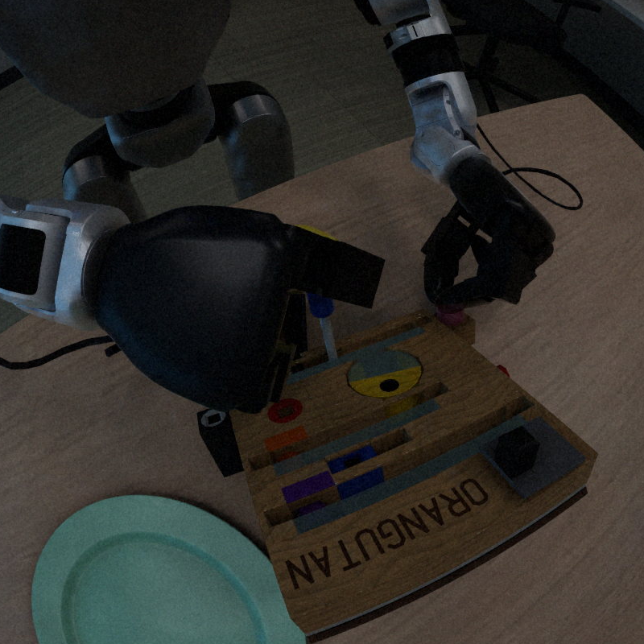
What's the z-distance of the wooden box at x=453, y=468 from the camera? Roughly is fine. 18 cm
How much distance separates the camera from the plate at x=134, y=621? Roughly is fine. 25 cm
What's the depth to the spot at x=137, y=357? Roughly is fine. 16 cm
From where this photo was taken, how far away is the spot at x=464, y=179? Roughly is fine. 28 cm
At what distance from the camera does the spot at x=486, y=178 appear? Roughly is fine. 26 cm
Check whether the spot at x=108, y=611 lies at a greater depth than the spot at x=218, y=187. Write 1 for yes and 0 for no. 0
